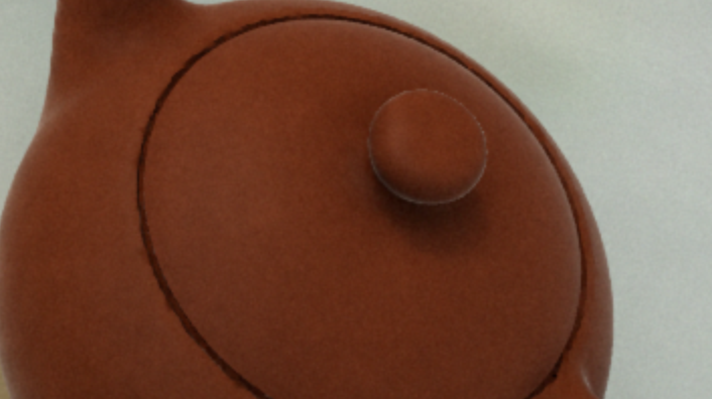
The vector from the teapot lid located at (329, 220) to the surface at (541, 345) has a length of 0.030 m.
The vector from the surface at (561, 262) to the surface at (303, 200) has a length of 0.035 m.
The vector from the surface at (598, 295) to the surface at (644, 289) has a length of 0.097 m.
